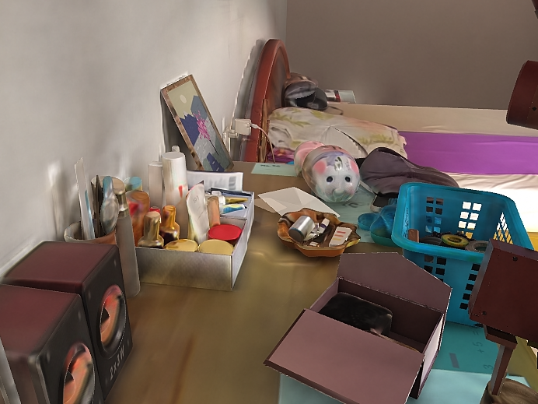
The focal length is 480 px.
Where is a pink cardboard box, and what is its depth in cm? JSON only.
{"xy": [312, 347], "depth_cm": 54.4}
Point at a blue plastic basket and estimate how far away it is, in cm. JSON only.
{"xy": [417, 207], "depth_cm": 82.3}
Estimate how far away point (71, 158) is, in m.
0.675
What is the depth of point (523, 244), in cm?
62.1
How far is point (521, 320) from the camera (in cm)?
43.8
